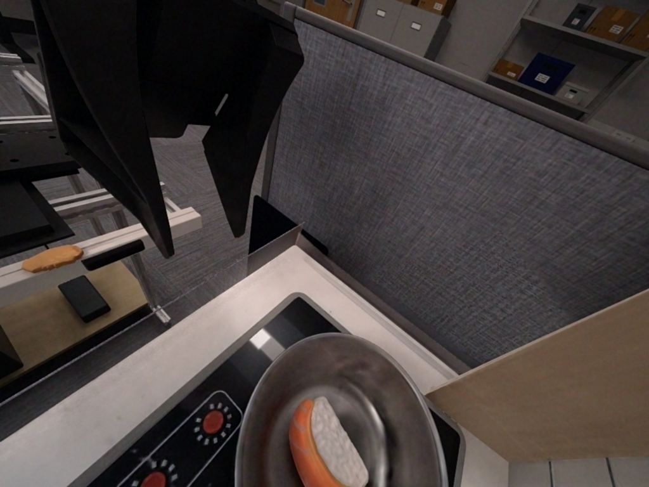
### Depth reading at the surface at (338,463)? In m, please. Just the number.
0.134

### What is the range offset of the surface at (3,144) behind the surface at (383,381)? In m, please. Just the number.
0.061

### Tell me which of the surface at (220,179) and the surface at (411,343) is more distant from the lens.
surface at (411,343)

